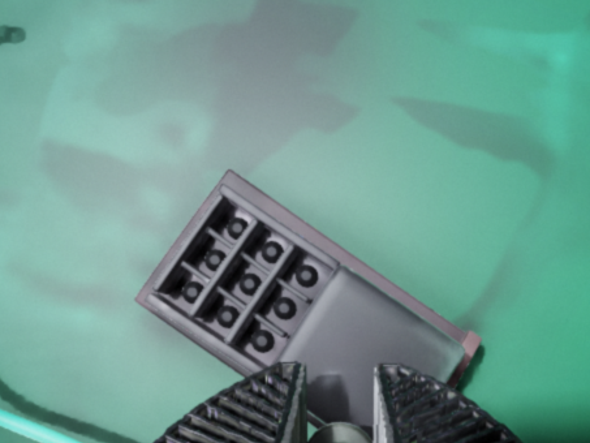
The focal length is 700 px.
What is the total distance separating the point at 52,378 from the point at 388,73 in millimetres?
156

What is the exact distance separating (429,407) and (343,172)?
12.1cm

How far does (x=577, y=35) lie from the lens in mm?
246

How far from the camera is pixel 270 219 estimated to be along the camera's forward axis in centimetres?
19.6

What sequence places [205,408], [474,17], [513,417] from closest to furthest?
[205,408] → [513,417] → [474,17]

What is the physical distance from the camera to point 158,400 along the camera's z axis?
0.24 m

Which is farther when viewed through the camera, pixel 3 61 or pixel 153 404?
pixel 3 61

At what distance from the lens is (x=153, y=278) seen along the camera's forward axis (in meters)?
0.22

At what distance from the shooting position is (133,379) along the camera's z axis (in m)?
0.24

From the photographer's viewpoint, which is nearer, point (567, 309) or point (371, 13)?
point (567, 309)

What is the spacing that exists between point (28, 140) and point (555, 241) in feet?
0.61

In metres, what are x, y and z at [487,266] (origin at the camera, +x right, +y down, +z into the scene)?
(0.066, 0.015, 0.235)

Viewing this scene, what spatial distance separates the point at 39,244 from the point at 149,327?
0.05 meters

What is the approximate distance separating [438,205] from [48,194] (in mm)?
135

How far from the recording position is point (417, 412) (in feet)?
0.44

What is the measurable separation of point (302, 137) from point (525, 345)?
10.5cm

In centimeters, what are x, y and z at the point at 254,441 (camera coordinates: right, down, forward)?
(-0.7, 3.9, 12.4)

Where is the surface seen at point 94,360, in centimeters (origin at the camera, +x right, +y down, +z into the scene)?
(-6.7, 4.7, 24.1)

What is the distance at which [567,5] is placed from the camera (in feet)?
0.81

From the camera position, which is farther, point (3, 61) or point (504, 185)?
point (3, 61)

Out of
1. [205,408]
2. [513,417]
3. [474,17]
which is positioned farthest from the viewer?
[474,17]

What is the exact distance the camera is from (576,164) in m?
0.24

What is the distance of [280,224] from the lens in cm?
19.5
